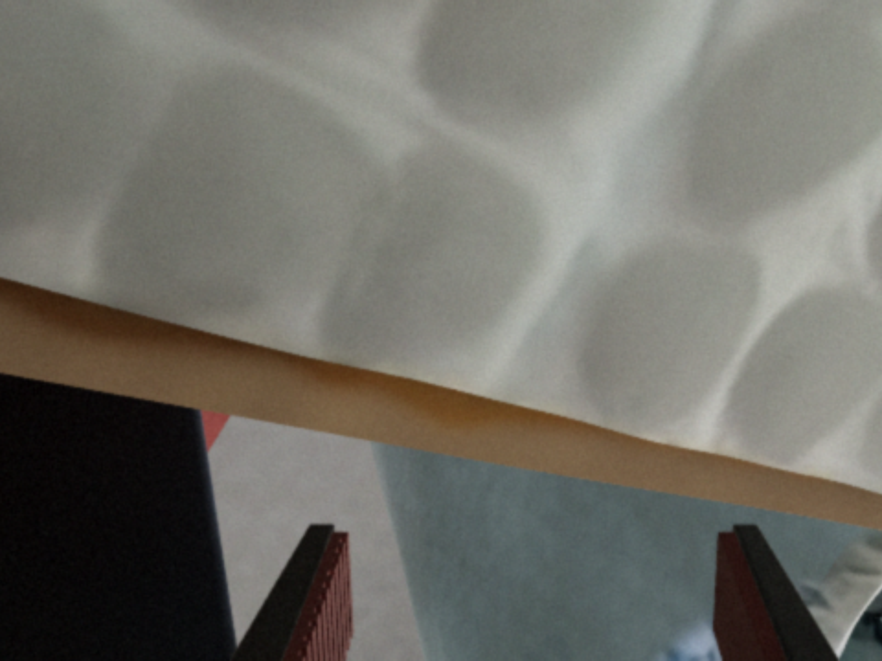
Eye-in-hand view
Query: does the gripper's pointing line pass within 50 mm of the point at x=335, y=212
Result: No.
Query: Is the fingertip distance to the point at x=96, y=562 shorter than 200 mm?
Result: No.
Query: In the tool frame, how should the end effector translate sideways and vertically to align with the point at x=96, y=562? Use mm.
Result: 228 mm to the left / 171 mm down.
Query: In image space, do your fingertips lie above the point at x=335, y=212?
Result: No.
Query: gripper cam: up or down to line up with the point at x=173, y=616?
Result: Down.
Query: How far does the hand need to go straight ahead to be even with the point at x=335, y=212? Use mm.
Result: 29 mm.
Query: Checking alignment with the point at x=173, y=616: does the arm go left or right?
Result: Left.
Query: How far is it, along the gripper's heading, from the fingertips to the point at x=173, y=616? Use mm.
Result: 316 mm.
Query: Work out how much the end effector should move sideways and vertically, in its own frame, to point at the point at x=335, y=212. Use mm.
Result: 41 mm to the left / 65 mm up.
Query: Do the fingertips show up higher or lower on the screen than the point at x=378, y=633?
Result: Higher.
